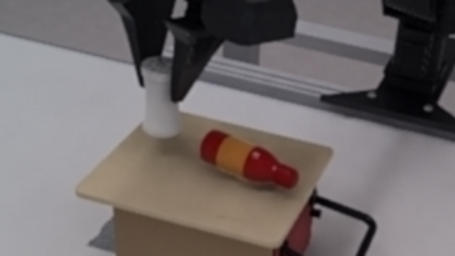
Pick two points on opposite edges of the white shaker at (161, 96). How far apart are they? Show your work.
Actual size ≈ 6.1 cm
Opposite edges: (160, 56), (162, 137)
Size in pixels = √((162 - 160)² + (137 - 56)²) = 81 px
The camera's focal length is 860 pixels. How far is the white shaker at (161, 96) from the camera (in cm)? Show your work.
Distance from the camera = focal length × actual size / size in pixels = 860 × 6.1 / 81 = 64.8 cm
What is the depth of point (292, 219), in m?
0.636
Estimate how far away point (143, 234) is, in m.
0.675
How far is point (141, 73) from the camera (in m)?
0.656
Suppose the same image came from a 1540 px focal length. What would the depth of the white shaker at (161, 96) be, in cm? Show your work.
Distance from the camera = focal length × actual size / size in pixels = 1540 × 6.1 / 81 = 116.0 cm
